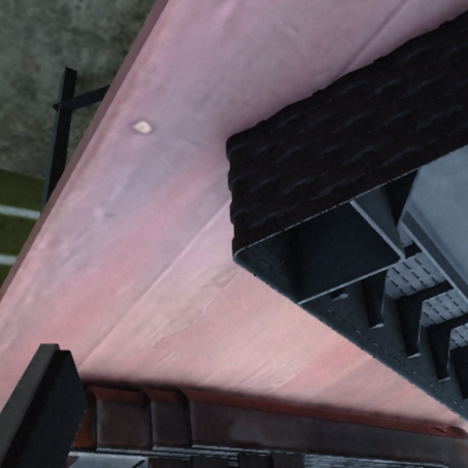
Only counting the approach direction, the surface at (267, 81) is forward of the fingertip plane by 0.20 metres.
Measured left/right from the fingertips, the surface at (267, 81) sits 0.02 metres left.
Only counting the approach direction, the surface at (416, 251) is forward of the fingertip plane by 0.25 metres.
The lateral offset of the surface at (416, 251) from the gripper fingertips is 0.08 metres right.
